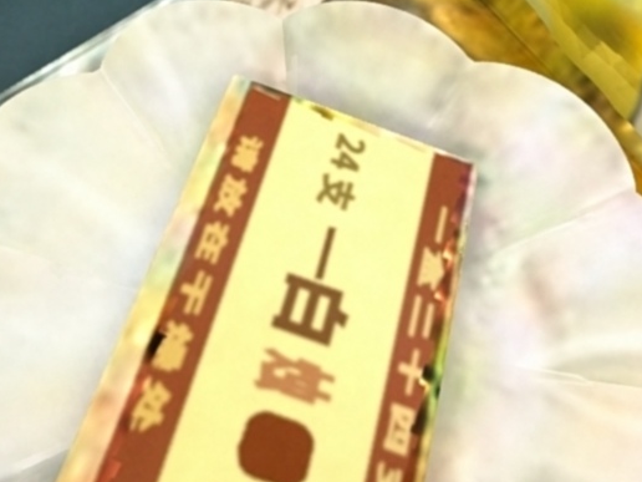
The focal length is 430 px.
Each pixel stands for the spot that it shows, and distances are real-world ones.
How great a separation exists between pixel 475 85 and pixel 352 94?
0.03 m

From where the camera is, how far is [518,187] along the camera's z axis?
0.421 ft

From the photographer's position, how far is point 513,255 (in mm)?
127

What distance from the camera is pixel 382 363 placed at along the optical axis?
0.320 feet

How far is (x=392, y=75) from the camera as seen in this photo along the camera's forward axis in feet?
0.41

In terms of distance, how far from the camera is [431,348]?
0.10 m

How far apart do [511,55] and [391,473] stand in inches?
5.73

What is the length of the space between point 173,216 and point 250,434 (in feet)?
0.16

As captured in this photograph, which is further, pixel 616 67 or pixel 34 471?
pixel 616 67

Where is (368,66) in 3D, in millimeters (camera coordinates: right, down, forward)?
(13, -50, 125)

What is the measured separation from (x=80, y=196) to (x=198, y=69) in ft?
0.15

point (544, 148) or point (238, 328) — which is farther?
point (544, 148)

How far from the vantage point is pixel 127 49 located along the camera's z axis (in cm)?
10.3

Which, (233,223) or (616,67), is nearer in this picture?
(233,223)

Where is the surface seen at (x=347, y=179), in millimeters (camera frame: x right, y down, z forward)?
(6, -15, 110)

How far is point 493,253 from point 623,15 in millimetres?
73

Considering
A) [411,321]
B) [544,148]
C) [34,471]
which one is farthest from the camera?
[544,148]

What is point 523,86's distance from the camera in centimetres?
12.4

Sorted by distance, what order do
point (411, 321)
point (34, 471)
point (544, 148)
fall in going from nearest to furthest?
point (34, 471)
point (411, 321)
point (544, 148)

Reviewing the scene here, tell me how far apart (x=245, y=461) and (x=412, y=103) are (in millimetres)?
101

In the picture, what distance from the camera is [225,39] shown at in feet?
0.37

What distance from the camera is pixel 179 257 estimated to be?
9.3 cm

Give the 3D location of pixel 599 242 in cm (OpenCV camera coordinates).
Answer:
(7.0, 0.0, 12.1)
